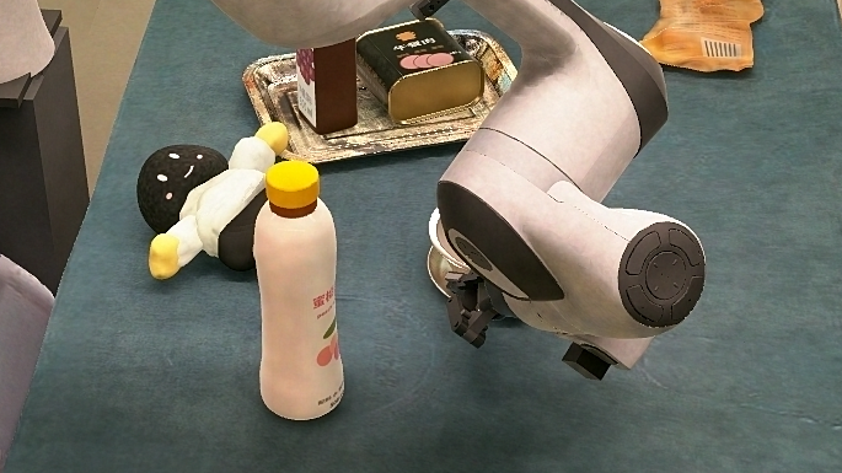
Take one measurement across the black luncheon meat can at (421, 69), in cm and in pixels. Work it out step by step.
Physical size ≈ 10.6 cm
Edges: (364, 84), (470, 57)
Size in the image = √((470 - 364)² + (84 - 57)²) = 109 px
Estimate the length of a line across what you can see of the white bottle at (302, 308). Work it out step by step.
Physical size ≈ 5.4 cm
Edges: (261, 311), (335, 307)
Size in the image = √((335 - 261)² + (311 - 307)²) = 74 px
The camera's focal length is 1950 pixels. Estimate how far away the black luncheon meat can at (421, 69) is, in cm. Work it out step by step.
Distance from the camera = focal length × physical size / size in the image = 1950 × 10.6 / 109 = 189.6 cm
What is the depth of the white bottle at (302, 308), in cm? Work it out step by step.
Distance from the camera = focal length × physical size / size in the image = 1950 × 5.4 / 74 = 142.3 cm
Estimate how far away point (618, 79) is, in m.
1.269
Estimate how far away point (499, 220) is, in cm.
124.7
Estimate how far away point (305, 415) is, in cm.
148.4
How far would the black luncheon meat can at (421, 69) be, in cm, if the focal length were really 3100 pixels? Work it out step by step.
Distance from the camera = focal length × physical size / size in the image = 3100 × 10.6 / 109 = 301.5 cm
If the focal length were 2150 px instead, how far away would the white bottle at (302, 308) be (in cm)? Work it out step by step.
Distance from the camera = focal length × physical size / size in the image = 2150 × 5.4 / 74 = 156.9 cm
